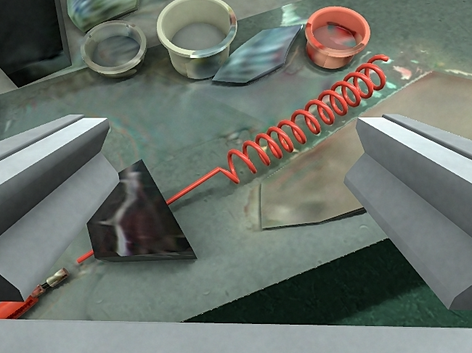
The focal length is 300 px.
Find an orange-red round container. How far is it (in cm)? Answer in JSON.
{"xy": [341, 39], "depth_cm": 68.7}
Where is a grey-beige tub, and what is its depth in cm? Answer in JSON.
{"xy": [118, 42], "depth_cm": 70.8}
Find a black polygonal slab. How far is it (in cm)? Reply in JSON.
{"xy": [17, 23], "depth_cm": 70.6}
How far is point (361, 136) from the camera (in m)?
0.090
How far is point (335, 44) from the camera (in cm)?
68.1
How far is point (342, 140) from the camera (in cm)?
61.6
